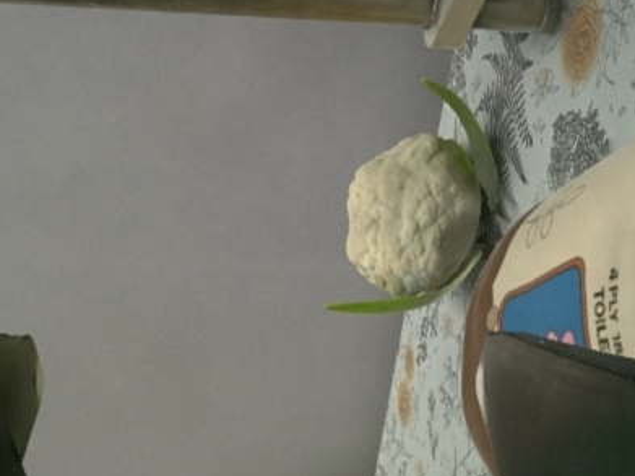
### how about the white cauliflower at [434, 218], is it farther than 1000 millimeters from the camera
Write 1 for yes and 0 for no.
0

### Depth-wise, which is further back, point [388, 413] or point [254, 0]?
point [388, 413]

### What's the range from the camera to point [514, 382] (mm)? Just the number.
122

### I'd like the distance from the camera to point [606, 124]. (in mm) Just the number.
395

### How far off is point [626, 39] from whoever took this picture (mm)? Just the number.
379

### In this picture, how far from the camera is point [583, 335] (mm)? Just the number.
190

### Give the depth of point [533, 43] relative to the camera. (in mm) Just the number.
474

